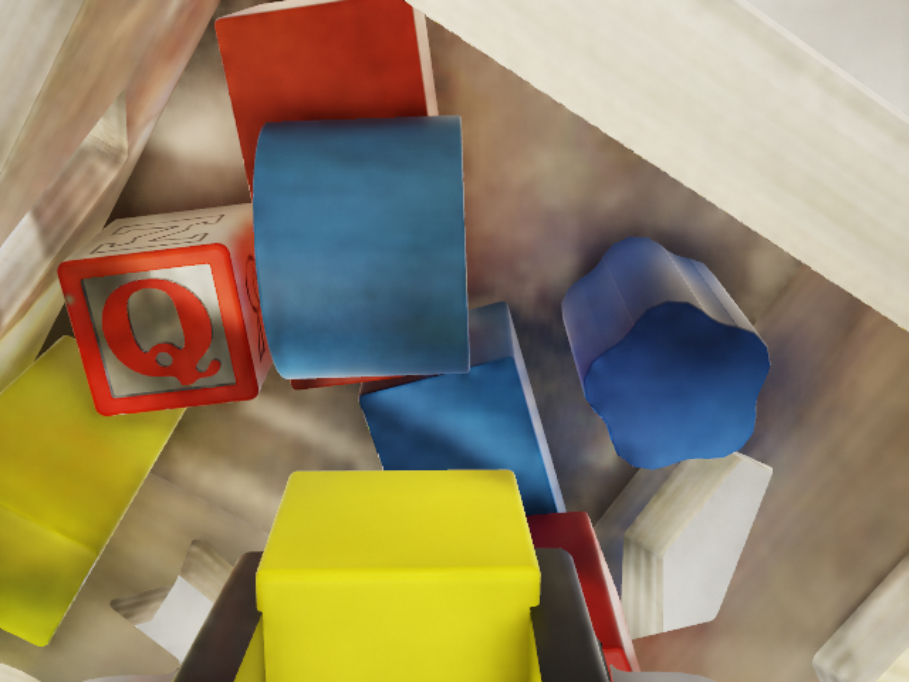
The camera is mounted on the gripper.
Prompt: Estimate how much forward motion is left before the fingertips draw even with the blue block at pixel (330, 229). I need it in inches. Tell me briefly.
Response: About 1.0 in, forward only.

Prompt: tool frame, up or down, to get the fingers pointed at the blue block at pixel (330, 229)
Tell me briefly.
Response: It's up.

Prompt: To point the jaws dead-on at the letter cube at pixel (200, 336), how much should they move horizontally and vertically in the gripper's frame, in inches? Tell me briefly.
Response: Approximately 1.5 in to the left and 1.2 in up.

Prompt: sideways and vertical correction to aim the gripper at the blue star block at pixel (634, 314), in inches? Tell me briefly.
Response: That's 1.4 in to the right and 1.3 in up.

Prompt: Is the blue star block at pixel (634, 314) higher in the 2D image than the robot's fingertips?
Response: Yes.

